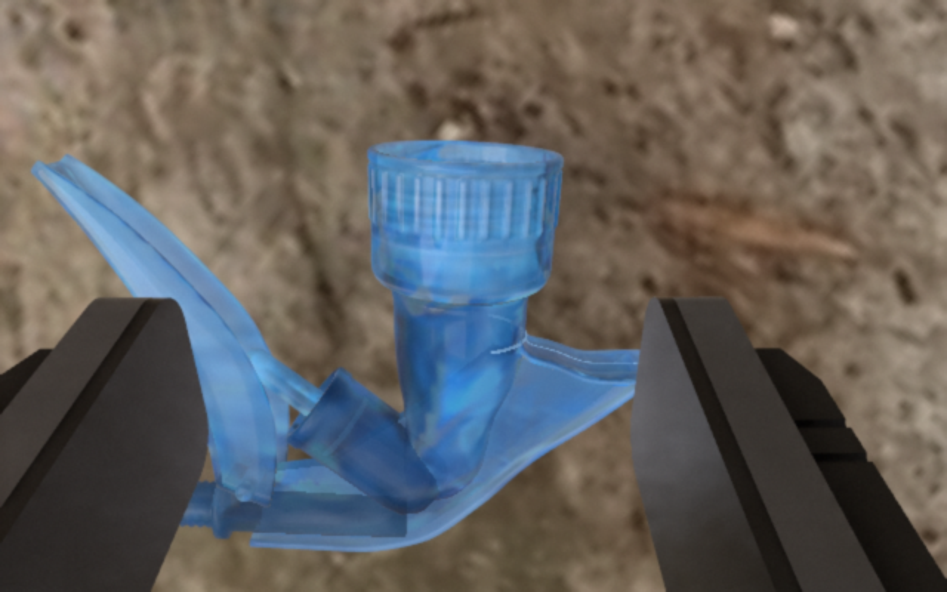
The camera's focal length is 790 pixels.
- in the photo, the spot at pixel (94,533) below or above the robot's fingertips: Below.
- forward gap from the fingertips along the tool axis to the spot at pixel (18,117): 69 millimetres.
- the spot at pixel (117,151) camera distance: 137 millimetres.
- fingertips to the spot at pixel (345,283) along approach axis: 57 millimetres.
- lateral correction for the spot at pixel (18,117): Left.
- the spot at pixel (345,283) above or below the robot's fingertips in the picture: Above.
